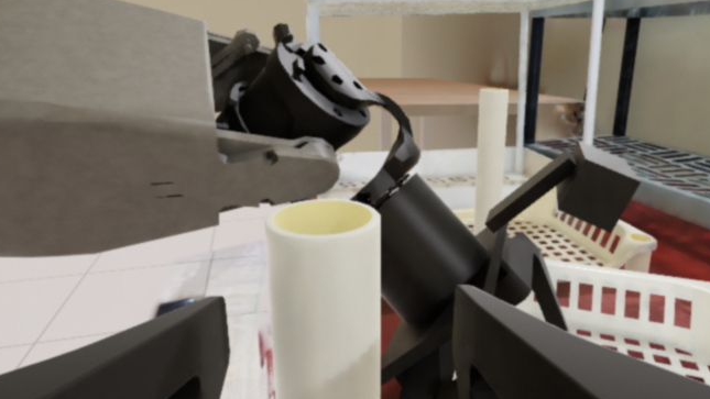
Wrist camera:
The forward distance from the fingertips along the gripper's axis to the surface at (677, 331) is 8 in.
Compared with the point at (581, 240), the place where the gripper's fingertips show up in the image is lower.
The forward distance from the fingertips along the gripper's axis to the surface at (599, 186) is 4 in.
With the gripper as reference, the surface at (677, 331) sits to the right.
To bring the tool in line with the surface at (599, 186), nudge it right.
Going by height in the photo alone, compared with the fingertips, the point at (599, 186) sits higher.
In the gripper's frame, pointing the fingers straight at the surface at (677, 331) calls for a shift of 8 in right and 6 in down.
